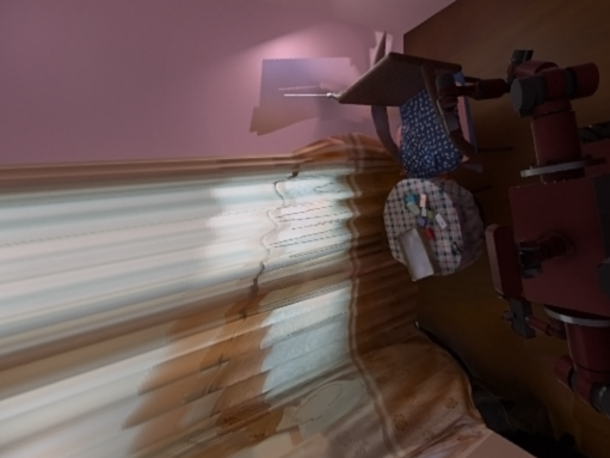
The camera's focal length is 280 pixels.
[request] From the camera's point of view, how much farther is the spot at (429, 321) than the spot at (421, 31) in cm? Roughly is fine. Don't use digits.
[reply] fifty-five centimetres
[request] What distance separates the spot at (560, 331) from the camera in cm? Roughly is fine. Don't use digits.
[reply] eighty-seven centimetres
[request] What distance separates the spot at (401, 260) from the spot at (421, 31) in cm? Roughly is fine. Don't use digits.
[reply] one hundred seventy-five centimetres
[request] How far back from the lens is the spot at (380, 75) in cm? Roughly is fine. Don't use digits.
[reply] one hundred twenty-six centimetres
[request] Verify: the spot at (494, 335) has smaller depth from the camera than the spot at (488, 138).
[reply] no
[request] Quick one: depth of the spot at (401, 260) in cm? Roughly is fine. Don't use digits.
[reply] one hundred seventy-six centimetres
